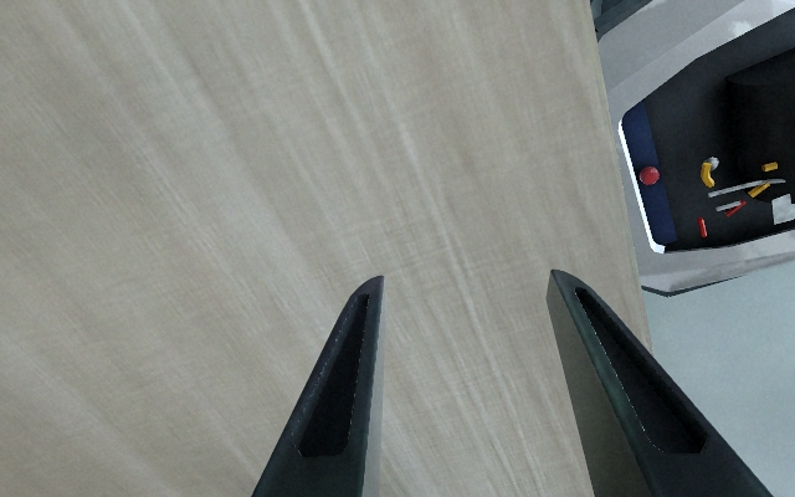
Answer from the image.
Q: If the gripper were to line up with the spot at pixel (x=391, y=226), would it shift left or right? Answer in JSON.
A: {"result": "left"}
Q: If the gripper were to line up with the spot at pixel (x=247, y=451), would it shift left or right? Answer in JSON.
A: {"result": "left"}
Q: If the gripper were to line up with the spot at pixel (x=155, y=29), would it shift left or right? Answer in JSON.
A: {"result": "left"}
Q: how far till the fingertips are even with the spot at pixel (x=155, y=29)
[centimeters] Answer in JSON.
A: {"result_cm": 7.0}
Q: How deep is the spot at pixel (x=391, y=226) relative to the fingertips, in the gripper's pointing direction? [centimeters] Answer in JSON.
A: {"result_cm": 6.9}
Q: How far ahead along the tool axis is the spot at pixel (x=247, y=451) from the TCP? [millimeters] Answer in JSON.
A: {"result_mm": 65}
